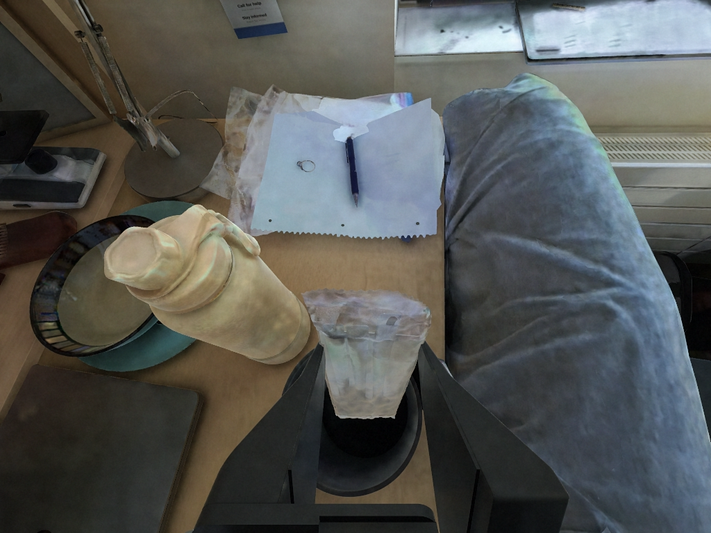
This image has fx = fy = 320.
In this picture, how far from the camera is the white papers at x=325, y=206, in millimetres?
486
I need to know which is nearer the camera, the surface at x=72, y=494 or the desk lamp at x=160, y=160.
surface at x=72, y=494
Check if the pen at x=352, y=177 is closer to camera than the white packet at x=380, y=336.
no
